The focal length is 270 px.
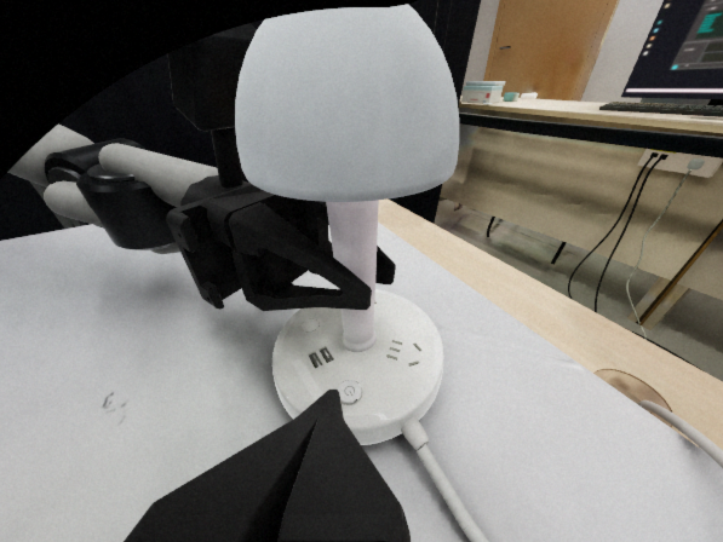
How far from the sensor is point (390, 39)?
0.071m

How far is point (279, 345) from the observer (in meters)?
0.186

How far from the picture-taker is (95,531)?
13.5 cm

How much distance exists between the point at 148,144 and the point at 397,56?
135.8 centimetres

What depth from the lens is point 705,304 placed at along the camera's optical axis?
110.6 centimetres

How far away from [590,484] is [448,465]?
2.96 inches

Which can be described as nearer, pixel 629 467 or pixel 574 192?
pixel 629 467

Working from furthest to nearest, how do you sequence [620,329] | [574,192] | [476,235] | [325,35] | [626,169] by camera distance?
[476,235] → [574,192] → [626,169] → [620,329] → [325,35]

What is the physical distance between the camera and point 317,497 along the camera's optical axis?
1.81 inches

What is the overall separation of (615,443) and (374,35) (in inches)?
9.42

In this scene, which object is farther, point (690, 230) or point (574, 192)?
point (574, 192)

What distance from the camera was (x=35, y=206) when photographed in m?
1.013

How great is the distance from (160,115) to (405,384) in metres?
1.328

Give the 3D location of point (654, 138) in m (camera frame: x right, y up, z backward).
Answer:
(0.681, 0.305, -0.594)

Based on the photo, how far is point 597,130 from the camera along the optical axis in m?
0.681

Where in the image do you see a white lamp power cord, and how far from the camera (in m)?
(652, 407), 0.179 m

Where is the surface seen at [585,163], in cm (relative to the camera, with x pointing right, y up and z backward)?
(89.7, 42.3, -103.2)

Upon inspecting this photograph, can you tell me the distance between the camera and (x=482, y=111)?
1348 mm
